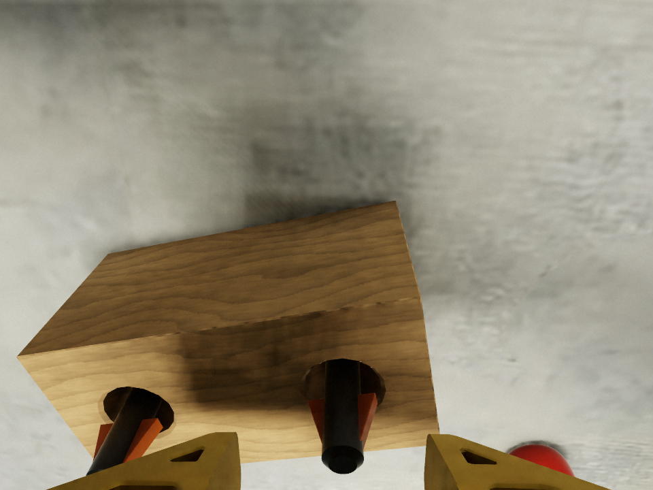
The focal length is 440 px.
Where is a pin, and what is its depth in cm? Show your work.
Pixel: (344, 407)
Edges: (314, 422), (376, 407)
Size in the image = sqrt((376 - 314)^2 + (422 - 407)^2) = 64 px
Real size ≈ 1.5 cm
Depth = focal length * real size / size in the image = 440 * 1.5 / 64 = 10.3 cm
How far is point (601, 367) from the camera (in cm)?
16.7
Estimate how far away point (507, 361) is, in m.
0.17
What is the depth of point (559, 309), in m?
0.15
